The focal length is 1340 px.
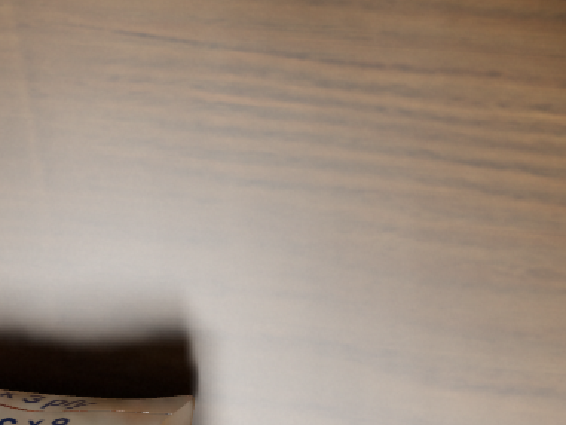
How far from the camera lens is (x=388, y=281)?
22.3 centimetres

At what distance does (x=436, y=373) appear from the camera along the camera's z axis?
22.5 cm

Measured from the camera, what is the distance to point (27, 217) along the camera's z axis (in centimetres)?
23.0

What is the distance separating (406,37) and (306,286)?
4.5 cm

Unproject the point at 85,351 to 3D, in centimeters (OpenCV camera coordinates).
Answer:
(-3.4, 2.4, 23.3)

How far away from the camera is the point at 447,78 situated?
21.5 centimetres

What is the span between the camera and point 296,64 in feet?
0.717

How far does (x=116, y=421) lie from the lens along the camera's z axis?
21.4 centimetres

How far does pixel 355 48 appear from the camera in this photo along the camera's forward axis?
21.7cm

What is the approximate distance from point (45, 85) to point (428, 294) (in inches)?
2.88

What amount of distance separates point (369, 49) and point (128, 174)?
46mm

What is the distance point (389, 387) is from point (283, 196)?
0.037m

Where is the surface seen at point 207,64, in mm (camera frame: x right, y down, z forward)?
(-13, -24, 221)

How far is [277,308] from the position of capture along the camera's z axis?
0.227m

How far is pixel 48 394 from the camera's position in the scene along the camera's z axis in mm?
236

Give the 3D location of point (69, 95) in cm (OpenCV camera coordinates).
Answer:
(-3.6, -2.0, 22.5)
